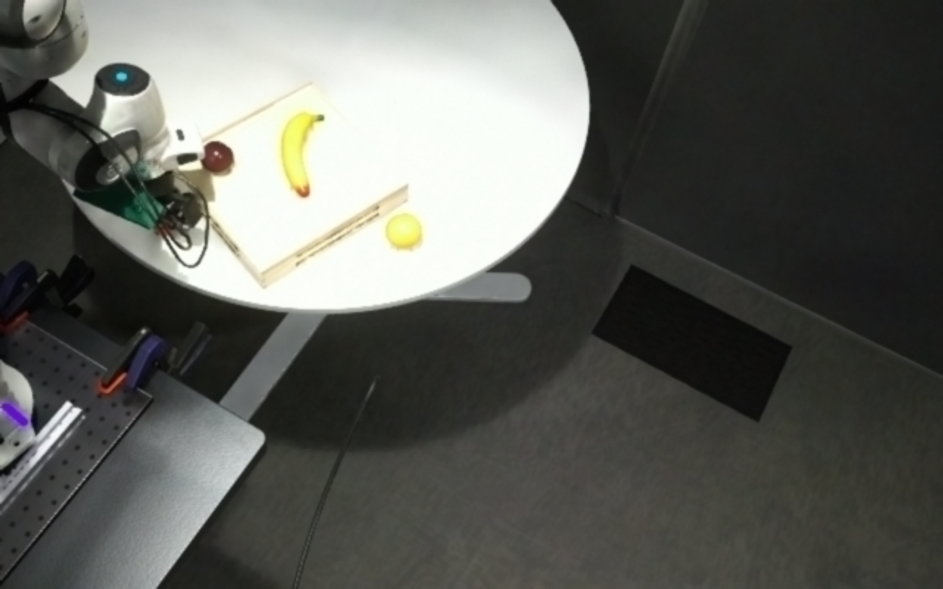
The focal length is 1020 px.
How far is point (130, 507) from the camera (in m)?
1.392
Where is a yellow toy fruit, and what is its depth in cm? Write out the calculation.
Pixel: (401, 237)
Endpoints: (386, 231), (422, 231)
Span in the image = 422 − 386 = 36 px
Real span ≈ 6.1 cm
Depth = focal length × real span ÷ span in the image = 1020 × 6.1 ÷ 36 = 172.8 cm
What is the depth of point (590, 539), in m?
2.269
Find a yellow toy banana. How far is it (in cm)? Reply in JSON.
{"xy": [296, 174], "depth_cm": 167.4}
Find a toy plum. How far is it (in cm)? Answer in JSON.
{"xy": [224, 159], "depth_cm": 166.9}
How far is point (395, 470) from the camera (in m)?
2.307
